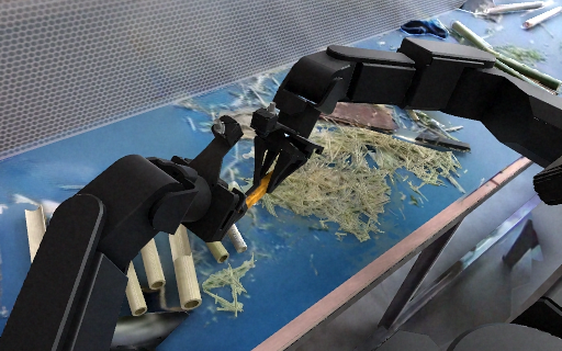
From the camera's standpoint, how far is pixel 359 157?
0.795m

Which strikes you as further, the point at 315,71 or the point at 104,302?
the point at 315,71

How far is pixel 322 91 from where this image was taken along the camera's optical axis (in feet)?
1.736

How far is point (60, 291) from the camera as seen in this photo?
282 millimetres

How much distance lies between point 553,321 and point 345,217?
416mm

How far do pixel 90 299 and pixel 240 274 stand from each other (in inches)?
12.77

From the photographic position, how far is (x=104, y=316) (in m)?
0.312

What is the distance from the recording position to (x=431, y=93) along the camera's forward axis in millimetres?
634

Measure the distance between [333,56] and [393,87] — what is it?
0.122 m

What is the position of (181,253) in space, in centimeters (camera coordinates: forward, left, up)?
(61.3, 16.0, -12.7)

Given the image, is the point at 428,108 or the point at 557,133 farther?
the point at 428,108

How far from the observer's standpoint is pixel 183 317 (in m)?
0.544

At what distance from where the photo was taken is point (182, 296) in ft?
1.779

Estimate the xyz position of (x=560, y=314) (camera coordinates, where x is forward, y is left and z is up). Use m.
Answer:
(0.281, -0.207, -0.103)

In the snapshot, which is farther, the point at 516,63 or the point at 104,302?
the point at 516,63

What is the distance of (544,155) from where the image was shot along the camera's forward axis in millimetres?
542

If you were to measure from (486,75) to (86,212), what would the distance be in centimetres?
63.3
